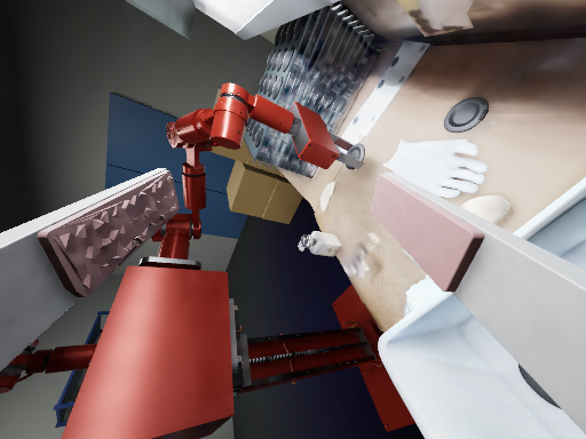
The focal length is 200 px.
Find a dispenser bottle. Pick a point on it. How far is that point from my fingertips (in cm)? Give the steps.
Where the fingertips would meet: at (278, 191), depth ≈ 9.8 cm
Dispenser bottle: at (315, 241), depth ≈ 55.7 cm
Ahead = object depth - fingertip depth = 55.7 - 9.8 = 45.9 cm
Right of the fingertips ≈ 6.8 cm
Down from the fingertips ≈ 7.4 cm
Distance = sqrt(ahead^2 + right^2 + down^2) = sqrt(45.9^2 + 6.8^2 + 7.4^2) = 47.0 cm
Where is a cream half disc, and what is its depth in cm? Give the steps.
Location: (325, 199)
Edges: (321, 208), (332, 181)
Size in the image = sqrt((332 - 321)^2 + (208 - 181)^2) = 29 px
Real size ≈ 9.5 cm
Distance = focal length * real size / size in the image = 200 * 9.5 / 29 = 65.5 cm
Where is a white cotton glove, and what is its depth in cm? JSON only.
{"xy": [430, 174], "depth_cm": 40.9}
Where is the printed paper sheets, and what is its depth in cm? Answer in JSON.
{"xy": [398, 70], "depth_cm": 53.7}
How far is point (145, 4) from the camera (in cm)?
23.1
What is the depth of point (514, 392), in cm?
26.6
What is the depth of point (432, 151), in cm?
41.6
